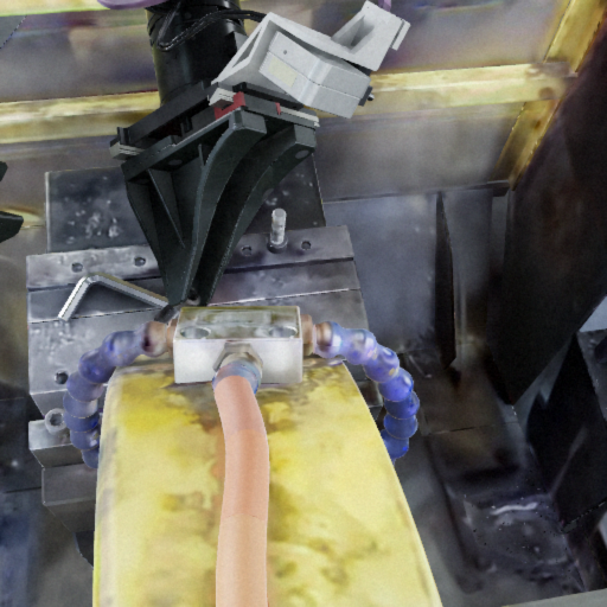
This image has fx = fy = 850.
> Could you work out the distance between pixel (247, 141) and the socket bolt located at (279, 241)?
7.2 inches
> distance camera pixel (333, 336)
13.9 inches
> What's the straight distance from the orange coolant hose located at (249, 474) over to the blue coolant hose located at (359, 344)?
4.4 inches
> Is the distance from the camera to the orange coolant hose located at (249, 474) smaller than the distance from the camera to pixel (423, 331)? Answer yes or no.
yes
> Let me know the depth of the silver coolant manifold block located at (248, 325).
13.5 inches
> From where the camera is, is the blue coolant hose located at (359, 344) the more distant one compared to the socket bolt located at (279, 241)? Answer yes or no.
no
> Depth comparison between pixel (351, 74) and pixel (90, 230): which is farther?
pixel (90, 230)
